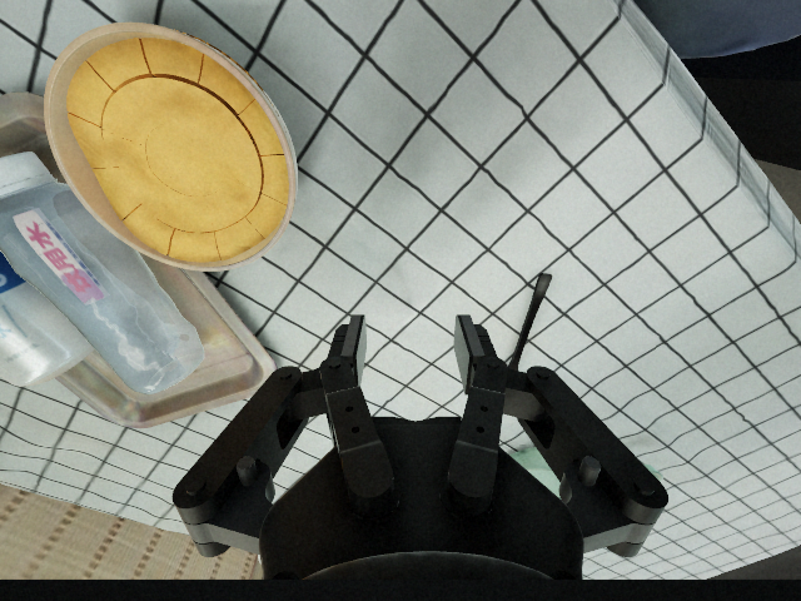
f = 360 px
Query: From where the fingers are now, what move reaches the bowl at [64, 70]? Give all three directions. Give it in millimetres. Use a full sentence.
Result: The end effector reaches the bowl with its fingertips after moving 153 mm left, 117 mm up and 33 mm forward.
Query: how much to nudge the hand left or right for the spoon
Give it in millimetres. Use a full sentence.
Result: Laterally, the spoon lies away from the gripper tips by 103 mm right.
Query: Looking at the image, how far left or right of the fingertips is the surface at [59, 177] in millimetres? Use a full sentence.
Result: To line the gripper up with the surface at [59, 177], it needs to move 224 mm left.
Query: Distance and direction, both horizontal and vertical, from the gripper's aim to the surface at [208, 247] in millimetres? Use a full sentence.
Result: To line the gripper up with the surface at [208, 247], it should move 118 mm left and 31 mm up.
